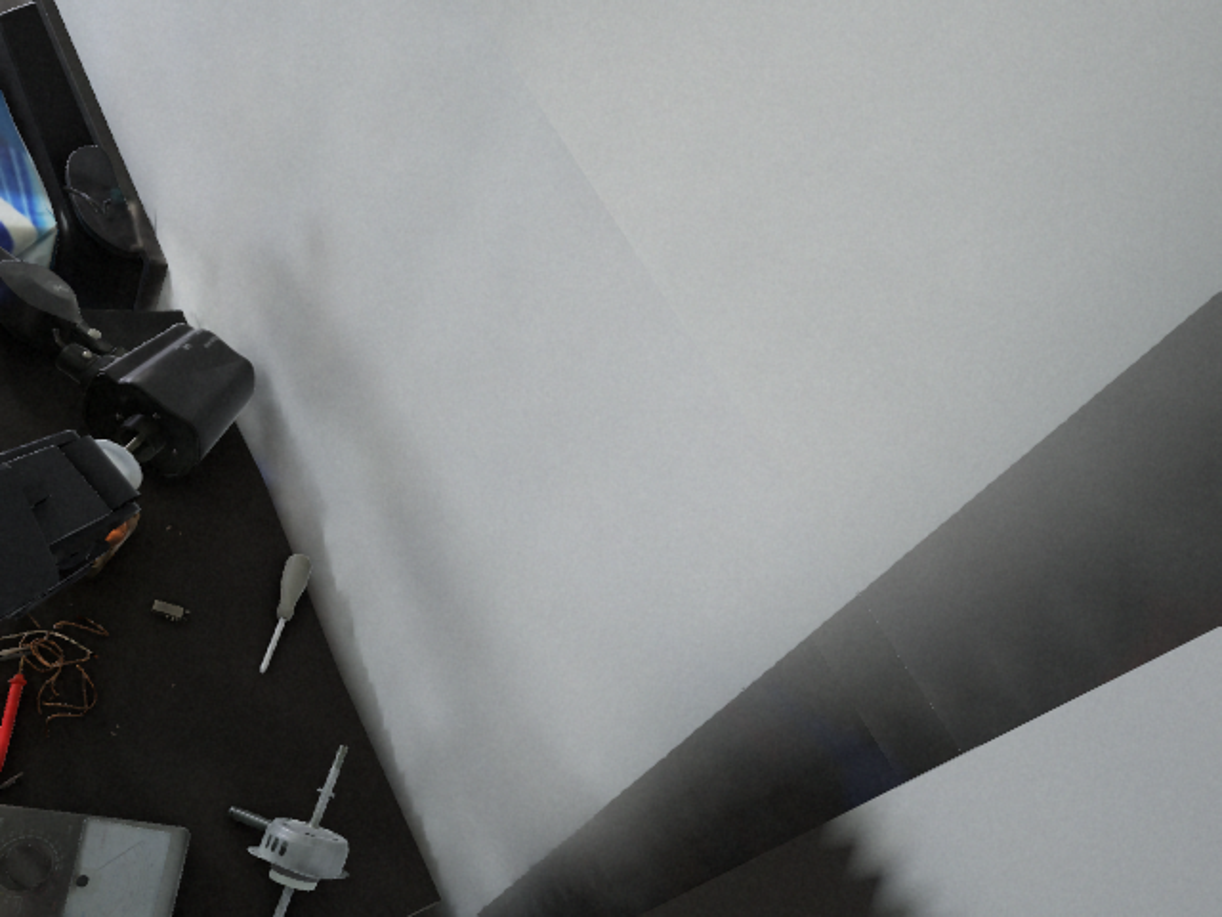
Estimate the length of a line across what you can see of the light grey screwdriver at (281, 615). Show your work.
True span ≈ 13.2 cm
Endpoints: (264, 670), (302, 554)
Span in pixels = √((302 − 264)² + (670 − 554)²) = 122 px
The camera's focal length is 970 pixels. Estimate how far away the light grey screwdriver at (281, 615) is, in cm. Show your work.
Distance from the camera = focal length × true span ÷ span in pixels = 970 × 13.2 ÷ 122 = 105.0 cm
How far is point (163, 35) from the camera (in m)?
1.171
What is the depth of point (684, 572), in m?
0.663
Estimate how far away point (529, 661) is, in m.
0.808
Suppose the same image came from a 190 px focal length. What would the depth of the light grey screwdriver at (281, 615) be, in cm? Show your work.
Distance from the camera = focal length × true span ÷ span in pixels = 190 × 13.2 ÷ 122 = 20.6 cm
